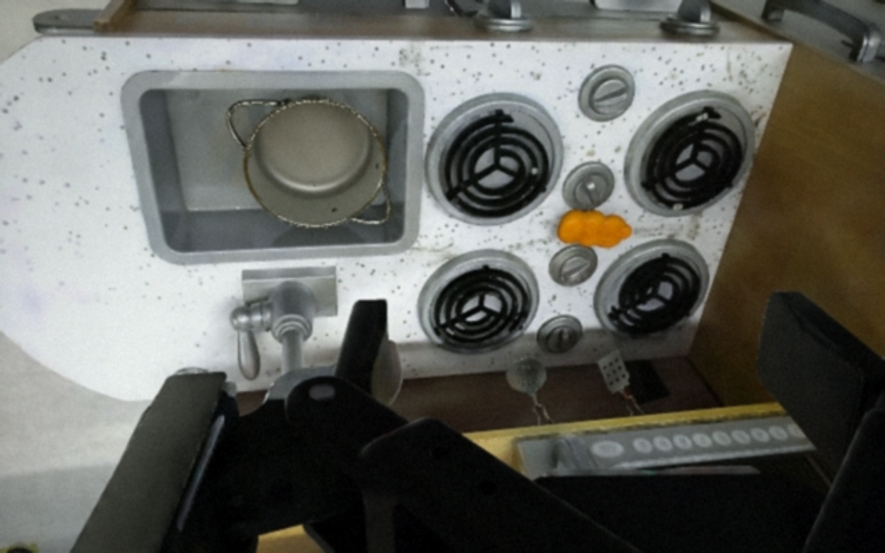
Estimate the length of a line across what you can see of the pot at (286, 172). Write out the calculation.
Actual span: about 13.0 cm
Edge pixels: (243, 167), (385, 151)
Apparent span = sqrt((385 - 243)^2 + (167 - 151)^2) = 143 px
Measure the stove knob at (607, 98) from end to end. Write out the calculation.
Actual span: about 3.4 cm
Edge pixels: (596, 110), (623, 83)
Apparent span = sqrt((623 - 596)^2 + (110 - 83)^2) = 38 px
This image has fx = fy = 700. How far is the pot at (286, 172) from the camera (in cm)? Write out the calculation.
Depth = focal length * actual span / apparent span = 700 * 13.0 / 143 = 63.6 cm
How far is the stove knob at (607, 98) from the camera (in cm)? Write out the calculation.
Depth = focal length * actual span / apparent span = 700 * 3.4 / 38 = 62.6 cm
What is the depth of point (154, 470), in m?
0.089
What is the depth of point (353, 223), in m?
0.717
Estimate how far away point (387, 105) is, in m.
0.686
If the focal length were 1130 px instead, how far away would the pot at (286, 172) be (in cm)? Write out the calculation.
Depth = focal length * actual span / apparent span = 1130 * 13.0 / 143 = 102.7 cm
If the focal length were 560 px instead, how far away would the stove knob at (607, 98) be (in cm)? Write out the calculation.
Depth = focal length * actual span / apparent span = 560 * 3.4 / 38 = 50.1 cm
